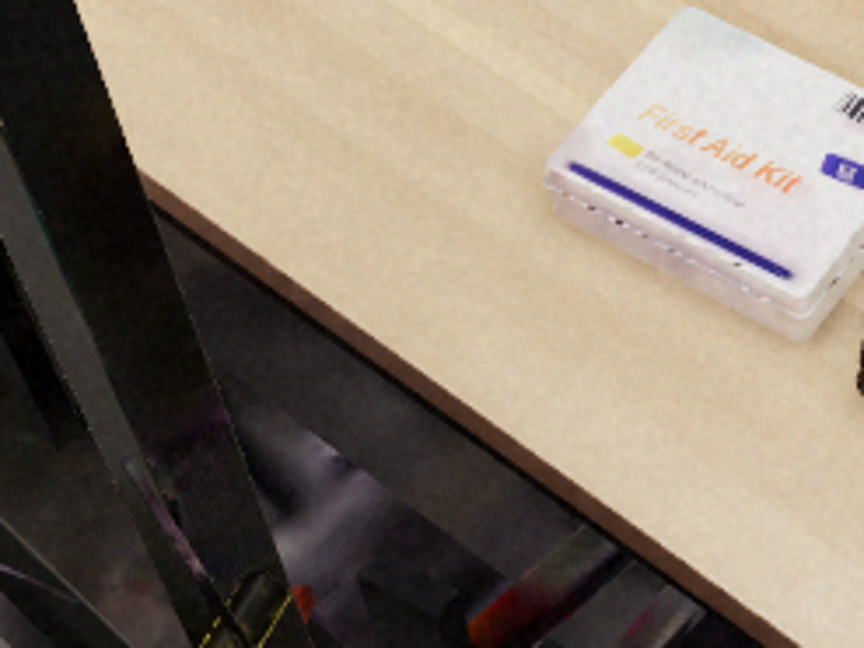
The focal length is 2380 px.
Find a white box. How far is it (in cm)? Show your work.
Pixel: (750, 229)
Edges: (681, 280), (798, 59)
Size in pixels = √((798 − 681)² + (280 − 59)²) = 250 px
True size ≈ 20.7 cm
Depth = focal length × true size / size in pixels = 2380 × 20.7 / 250 = 197.1 cm
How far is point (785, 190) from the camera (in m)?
1.838
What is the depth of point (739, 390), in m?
1.818
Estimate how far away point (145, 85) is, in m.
1.994
